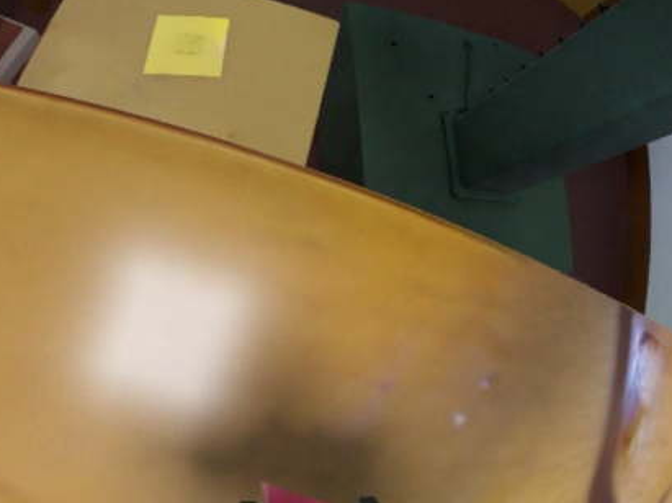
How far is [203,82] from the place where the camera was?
0.456 metres

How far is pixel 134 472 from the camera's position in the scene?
0.488 ft

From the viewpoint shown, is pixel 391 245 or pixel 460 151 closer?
pixel 391 245

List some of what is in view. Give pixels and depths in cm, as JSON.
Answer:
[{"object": "yellow paper square", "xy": [180, 61], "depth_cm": 44.8}]

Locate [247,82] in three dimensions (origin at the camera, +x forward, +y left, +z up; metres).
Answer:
(0.474, 0.107, 0.217)

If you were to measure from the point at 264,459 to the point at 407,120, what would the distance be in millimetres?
691

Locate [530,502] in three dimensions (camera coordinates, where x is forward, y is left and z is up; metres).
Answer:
(0.218, -0.141, -0.166)

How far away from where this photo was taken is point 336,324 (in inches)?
7.36

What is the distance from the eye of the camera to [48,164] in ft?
0.497

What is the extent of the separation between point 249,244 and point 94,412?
107 mm

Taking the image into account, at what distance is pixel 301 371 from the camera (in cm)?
17.9

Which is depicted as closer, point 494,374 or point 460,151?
point 494,374

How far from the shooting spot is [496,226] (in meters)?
0.778

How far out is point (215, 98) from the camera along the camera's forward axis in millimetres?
458

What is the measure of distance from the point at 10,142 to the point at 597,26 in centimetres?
61.9

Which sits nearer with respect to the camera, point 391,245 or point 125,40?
point 391,245

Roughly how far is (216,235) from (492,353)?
0.534 ft

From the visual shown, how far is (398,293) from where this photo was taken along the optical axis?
0.653 ft
